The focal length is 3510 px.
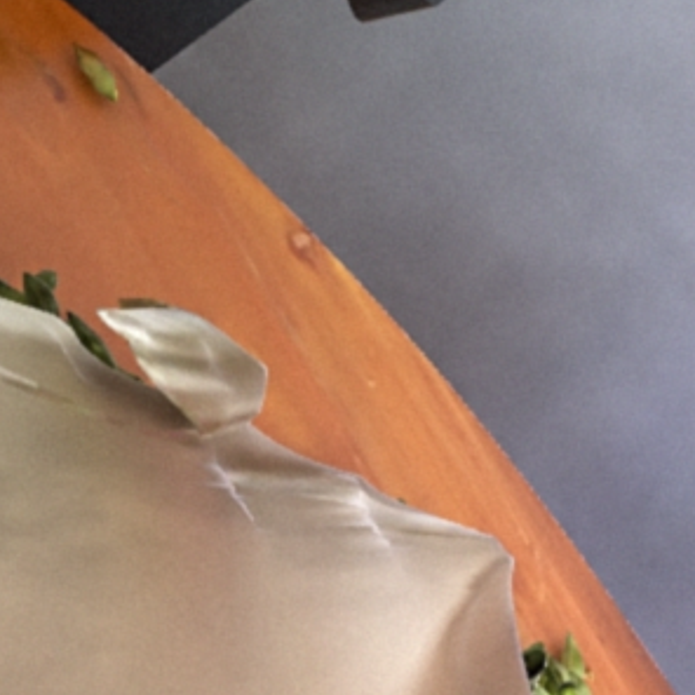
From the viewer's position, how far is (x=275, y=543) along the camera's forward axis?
1.081 meters

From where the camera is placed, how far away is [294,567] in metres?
1.079

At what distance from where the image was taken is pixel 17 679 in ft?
3.195

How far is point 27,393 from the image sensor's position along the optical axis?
3.443 ft

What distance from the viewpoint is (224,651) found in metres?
1.037

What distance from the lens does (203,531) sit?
1.057m

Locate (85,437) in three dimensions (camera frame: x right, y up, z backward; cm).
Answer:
(-7.8, -2.7, -105.2)

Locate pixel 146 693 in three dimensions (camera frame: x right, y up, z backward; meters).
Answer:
(-0.057, -0.099, -1.007)

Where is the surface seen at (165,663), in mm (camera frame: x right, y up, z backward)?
(-53, -91, -1018)

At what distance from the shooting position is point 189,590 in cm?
103.9

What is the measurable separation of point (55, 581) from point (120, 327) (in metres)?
0.104

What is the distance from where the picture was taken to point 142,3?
5.294 ft

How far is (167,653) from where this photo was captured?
102.0 cm
